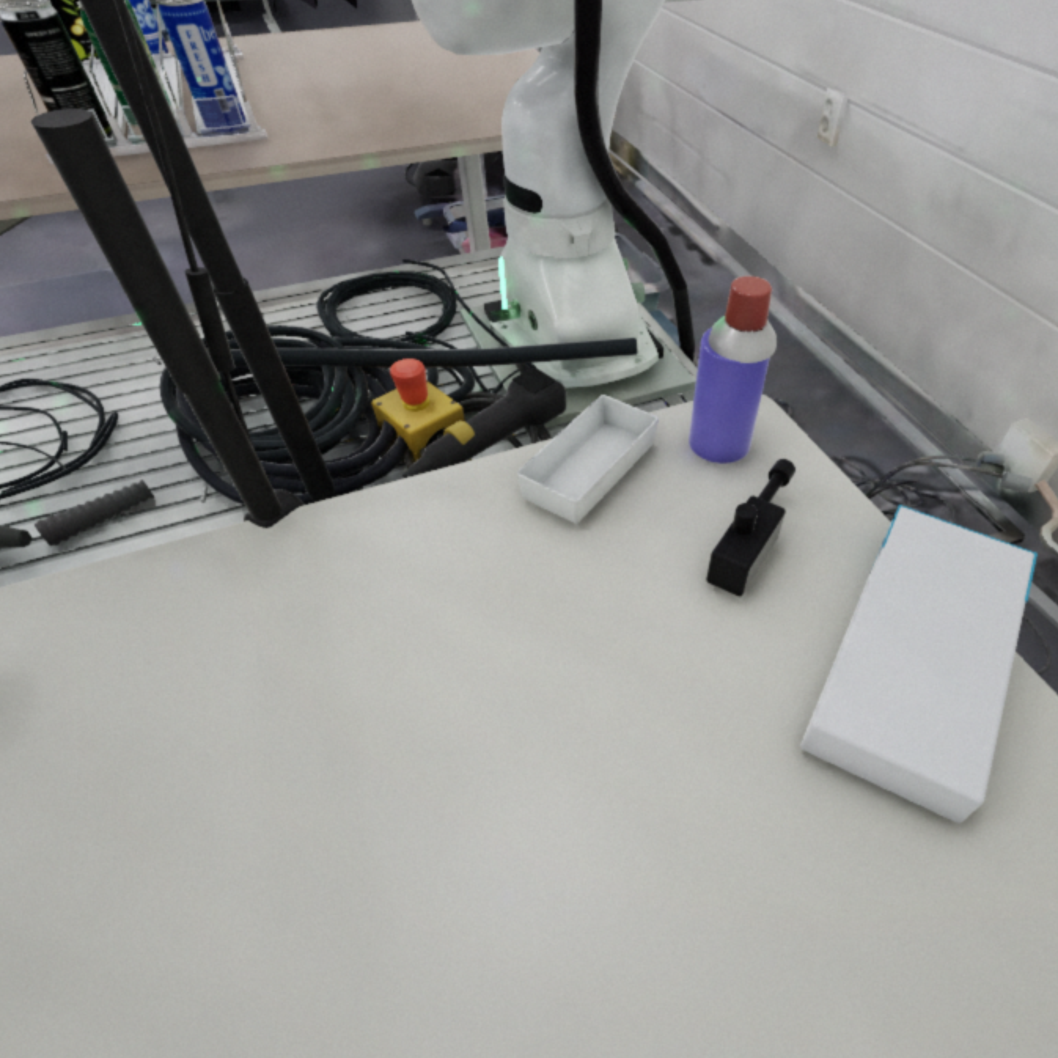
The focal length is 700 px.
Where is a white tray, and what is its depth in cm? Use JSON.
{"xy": [590, 450], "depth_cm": 61.2}
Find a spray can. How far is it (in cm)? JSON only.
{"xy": [741, 351], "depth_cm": 52.6}
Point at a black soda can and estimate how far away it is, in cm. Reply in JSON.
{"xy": [57, 73], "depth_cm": 79.3}
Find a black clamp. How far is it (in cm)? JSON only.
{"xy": [760, 514], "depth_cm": 52.3}
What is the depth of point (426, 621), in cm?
49.5
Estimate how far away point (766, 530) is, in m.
0.512
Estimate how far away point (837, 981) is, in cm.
35.8
